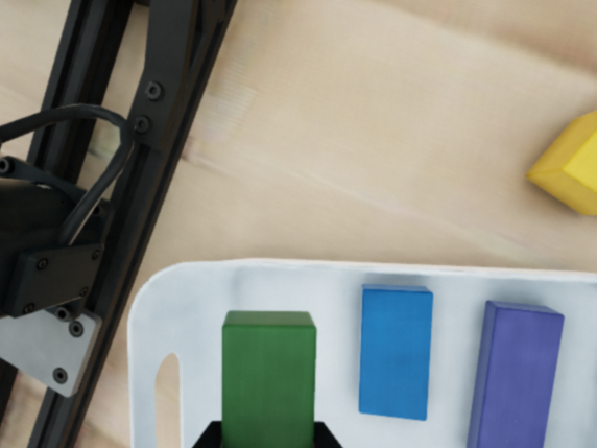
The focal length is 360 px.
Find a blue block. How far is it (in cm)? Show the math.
Position in the image: (381, 346)
Endpoints: (391, 416), (397, 285)
Span in the image = sqrt((397 - 391)**2 + (416 - 285)**2) = 131 px
True span ~ 6.2 cm
Distance from the camera = focal length * true span / span in the image = 360 * 6.2 / 131 = 17.0 cm
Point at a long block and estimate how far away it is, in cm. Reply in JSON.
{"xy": [527, 386], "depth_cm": 15.5}
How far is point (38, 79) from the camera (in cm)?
21.3
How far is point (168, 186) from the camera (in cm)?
20.0
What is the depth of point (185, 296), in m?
0.15
